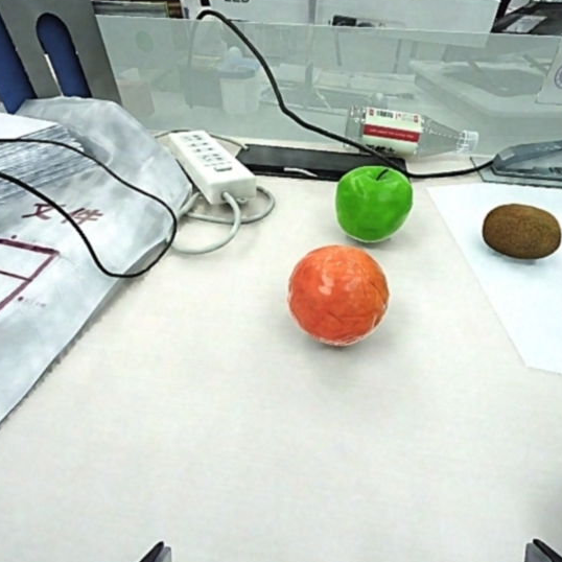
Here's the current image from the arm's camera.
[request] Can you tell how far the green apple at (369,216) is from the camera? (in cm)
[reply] 33.4 cm
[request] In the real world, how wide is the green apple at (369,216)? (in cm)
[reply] 7.7 cm
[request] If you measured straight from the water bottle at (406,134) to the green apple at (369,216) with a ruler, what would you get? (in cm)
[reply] 24.4 cm
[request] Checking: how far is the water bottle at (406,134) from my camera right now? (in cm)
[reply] 50.8 cm
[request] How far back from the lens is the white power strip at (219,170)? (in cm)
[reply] 40.2 cm
